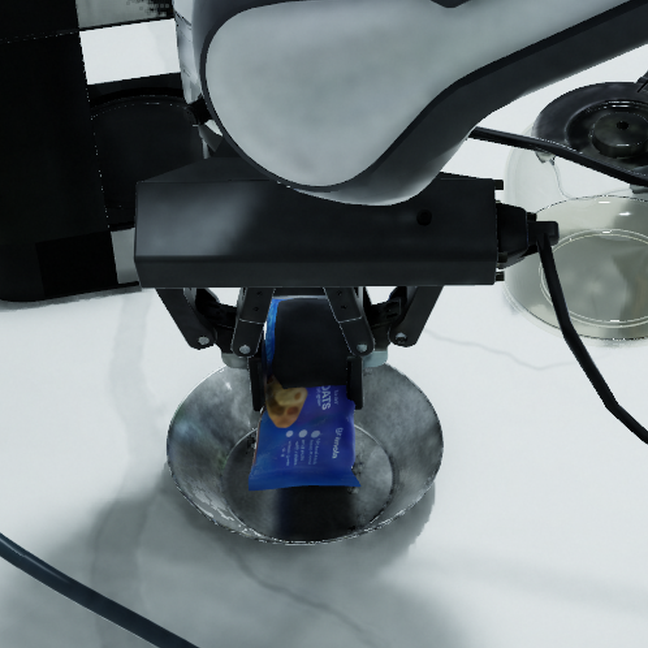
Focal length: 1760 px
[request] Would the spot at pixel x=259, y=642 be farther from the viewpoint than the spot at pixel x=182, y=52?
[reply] Yes.
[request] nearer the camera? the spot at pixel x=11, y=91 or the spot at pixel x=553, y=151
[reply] That would be the spot at pixel x=553, y=151.
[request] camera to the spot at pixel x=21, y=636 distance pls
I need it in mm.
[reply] Somewhere near 819 millimetres.
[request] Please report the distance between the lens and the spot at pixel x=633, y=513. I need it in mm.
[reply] It's roughly 855 millimetres from the lens.
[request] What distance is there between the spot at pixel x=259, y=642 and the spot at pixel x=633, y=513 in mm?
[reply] Straight line: 194 millimetres.
